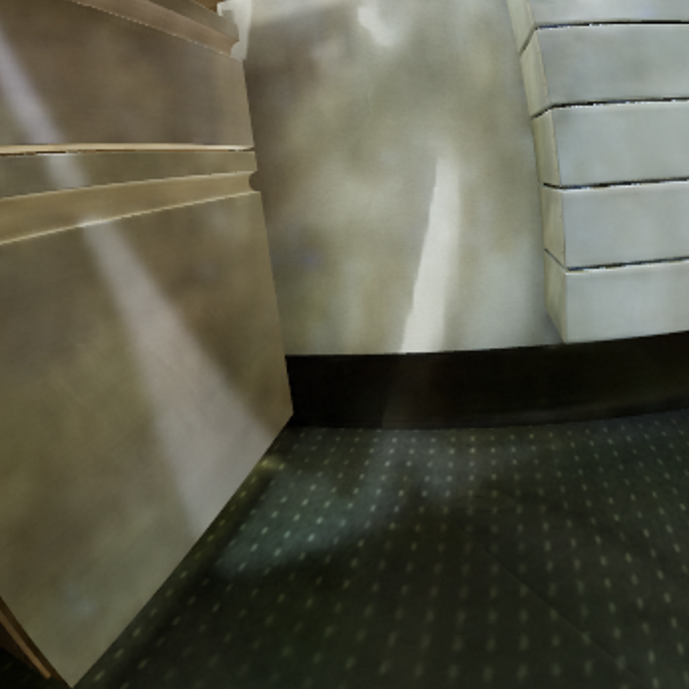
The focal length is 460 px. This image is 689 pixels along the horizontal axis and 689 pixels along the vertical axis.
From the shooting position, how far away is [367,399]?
618mm

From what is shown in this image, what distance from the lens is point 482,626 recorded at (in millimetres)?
316

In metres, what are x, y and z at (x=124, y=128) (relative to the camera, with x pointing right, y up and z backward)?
(-0.141, 0.135, -0.249)

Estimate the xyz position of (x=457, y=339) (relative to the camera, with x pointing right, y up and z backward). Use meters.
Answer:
(0.138, 0.003, -0.561)

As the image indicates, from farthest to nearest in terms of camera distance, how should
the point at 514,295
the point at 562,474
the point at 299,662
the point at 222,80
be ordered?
the point at 514,295
the point at 562,474
the point at 222,80
the point at 299,662

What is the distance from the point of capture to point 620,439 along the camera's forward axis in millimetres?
499

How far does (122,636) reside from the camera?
317mm

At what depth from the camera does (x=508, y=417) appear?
579mm

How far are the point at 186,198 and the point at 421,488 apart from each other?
0.381 m

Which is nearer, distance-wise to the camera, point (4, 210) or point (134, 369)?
point (4, 210)

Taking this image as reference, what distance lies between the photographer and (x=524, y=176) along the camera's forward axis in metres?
0.471

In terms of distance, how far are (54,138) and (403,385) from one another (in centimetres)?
49.0

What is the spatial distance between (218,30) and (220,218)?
0.609 ft

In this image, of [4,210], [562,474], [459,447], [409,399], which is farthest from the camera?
[409,399]

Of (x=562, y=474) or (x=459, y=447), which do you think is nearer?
(x=562, y=474)

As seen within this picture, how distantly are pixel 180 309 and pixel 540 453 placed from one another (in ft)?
1.416

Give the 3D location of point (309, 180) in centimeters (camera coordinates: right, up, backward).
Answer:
(-4.0, 19.7, -53.1)

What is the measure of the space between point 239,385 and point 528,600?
317 mm

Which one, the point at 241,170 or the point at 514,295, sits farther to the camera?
the point at 514,295

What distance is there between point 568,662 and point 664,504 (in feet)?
0.669

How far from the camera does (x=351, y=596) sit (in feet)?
1.202

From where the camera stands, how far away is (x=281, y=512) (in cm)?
48.2

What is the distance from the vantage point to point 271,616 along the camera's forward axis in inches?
13.75
